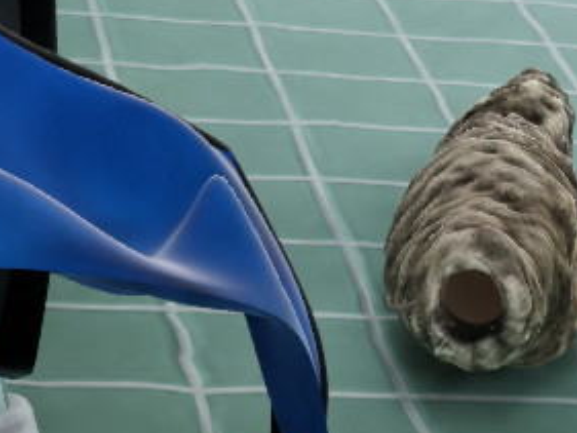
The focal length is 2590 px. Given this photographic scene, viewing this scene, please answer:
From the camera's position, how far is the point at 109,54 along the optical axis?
0.727m

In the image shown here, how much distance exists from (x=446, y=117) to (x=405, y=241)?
0.480 feet

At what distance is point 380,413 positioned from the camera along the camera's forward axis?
0.553m

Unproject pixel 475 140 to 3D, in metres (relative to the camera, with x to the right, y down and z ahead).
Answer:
(0.041, -0.017, 0.575)

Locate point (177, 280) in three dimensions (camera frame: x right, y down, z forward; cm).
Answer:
(-1.2, 0.7, 28.4)

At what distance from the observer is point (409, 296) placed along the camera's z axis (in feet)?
1.802

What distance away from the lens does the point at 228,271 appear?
0.302 metres

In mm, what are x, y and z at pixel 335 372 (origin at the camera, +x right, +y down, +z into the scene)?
(10, 34, 568)

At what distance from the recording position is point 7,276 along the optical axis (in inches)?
14.42

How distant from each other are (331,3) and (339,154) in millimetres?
124

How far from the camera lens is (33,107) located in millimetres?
347

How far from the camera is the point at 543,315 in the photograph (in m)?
0.549

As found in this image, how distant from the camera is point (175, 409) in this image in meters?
0.542

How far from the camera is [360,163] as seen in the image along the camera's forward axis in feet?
2.219

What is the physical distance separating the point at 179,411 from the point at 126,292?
0.768 ft
